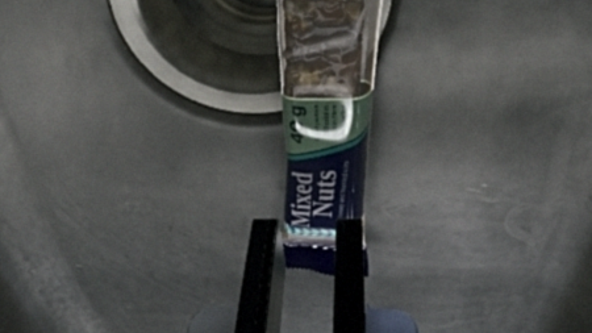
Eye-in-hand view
What is the distance that the fingertips are from the granola bar at [342, 32]?
[A] 1.4 inches [B] 3.0 inches [C] 6.2 inches
-> [B] 3.0 inches
